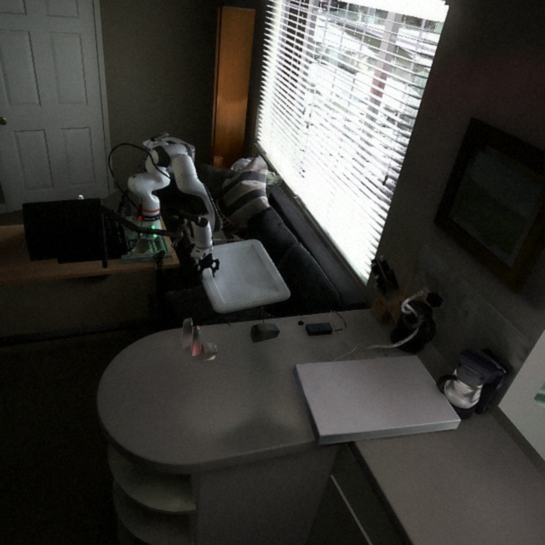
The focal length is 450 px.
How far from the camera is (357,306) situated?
96.37 inches

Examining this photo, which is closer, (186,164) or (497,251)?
(497,251)

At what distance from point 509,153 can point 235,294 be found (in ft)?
4.60

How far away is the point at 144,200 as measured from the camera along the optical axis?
2590mm

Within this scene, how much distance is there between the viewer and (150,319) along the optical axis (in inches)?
123.95

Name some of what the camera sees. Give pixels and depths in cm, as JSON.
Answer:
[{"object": "power adapter", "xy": [324, 330], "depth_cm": 193.1}, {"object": "coffee maker", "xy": [470, 366], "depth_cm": 154.5}, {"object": "striped pillow", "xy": [253, 177], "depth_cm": 321.6}, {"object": "white lid", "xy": [238, 261], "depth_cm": 259.9}, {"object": "coffee pot", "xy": [455, 392], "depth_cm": 161.2}]

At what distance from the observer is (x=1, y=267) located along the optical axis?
237.8 cm

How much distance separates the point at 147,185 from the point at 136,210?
4.532 ft

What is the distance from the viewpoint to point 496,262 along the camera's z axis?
157.2 cm

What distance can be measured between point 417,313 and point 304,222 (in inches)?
57.11

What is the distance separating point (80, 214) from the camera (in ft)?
8.47

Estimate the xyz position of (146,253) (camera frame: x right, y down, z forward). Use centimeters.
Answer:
(-72.7, -11.1, 260.5)

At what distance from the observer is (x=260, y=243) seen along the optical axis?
106.67 inches

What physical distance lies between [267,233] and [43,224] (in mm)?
1366

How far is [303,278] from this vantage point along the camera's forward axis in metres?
2.56

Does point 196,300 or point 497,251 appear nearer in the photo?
point 497,251

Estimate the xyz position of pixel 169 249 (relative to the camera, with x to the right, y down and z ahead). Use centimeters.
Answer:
(-61.3, -13.4, 266.5)

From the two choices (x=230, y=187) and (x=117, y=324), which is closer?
(x=117, y=324)
